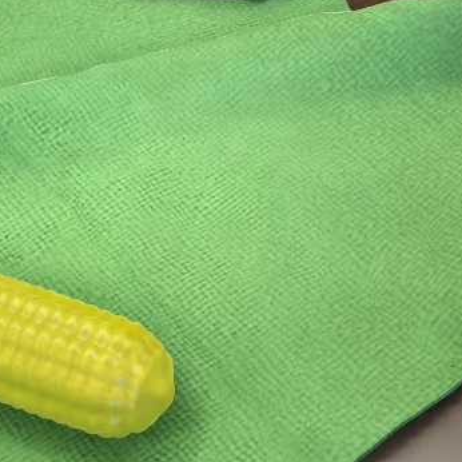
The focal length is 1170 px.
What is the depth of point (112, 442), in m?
0.312
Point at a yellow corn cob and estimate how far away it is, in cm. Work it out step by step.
Location: (34, 357)
Opposite edges: (3, 402), (43, 288)
Size in the image = √((43 - 3)² + (402 - 288)²) = 121 px
Physical size ≈ 3.2 cm
Depth = focal length × physical size / size in the image = 1170 × 3.2 / 121 = 30.9 cm
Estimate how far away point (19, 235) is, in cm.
36.3
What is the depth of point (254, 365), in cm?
32.1
